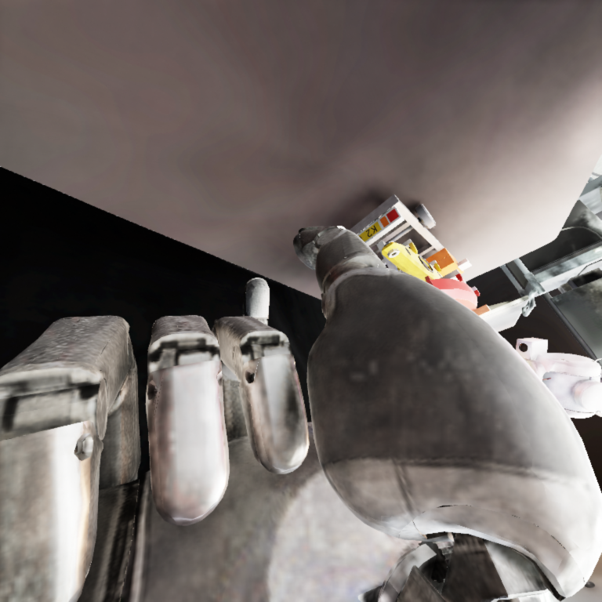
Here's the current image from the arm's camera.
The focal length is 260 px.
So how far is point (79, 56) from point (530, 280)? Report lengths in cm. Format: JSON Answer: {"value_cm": 176.2}
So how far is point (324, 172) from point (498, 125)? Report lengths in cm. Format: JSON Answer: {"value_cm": 24.5}
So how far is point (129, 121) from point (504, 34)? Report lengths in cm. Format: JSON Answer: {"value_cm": 36.6}
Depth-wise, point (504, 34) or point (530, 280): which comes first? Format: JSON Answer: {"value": "point (504, 34)"}
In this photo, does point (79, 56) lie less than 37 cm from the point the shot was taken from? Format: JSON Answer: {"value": true}
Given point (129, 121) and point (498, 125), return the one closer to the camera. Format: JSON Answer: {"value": "point (129, 121)"}
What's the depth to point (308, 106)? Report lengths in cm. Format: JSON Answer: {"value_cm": 26.2}
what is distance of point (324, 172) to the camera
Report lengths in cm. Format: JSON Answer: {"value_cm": 33.8}
